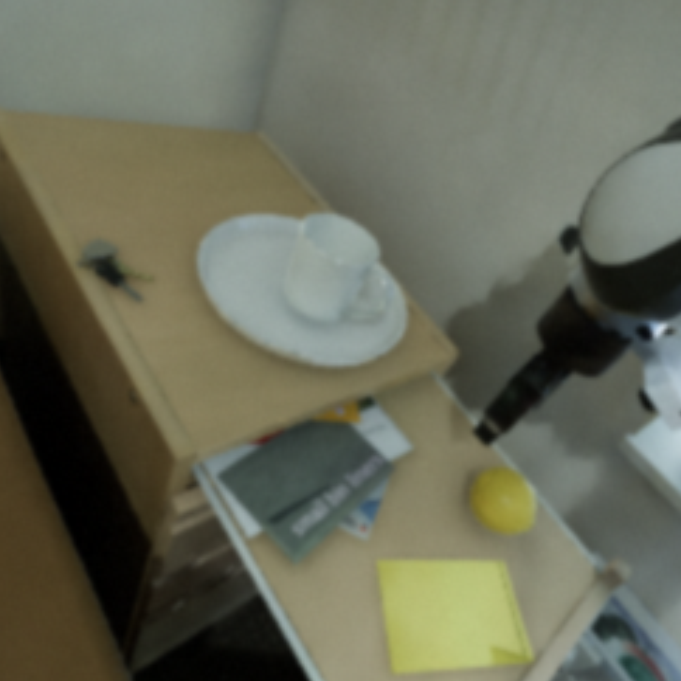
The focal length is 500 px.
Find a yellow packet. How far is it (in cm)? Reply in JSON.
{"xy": [457, 609], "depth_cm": 47.1}
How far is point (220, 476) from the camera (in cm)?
45.7
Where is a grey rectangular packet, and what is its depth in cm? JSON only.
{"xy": [319, 493], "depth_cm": 48.6}
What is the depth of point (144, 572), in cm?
56.8
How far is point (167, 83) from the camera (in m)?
0.905
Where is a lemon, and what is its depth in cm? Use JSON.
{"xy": [513, 510], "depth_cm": 51.4}
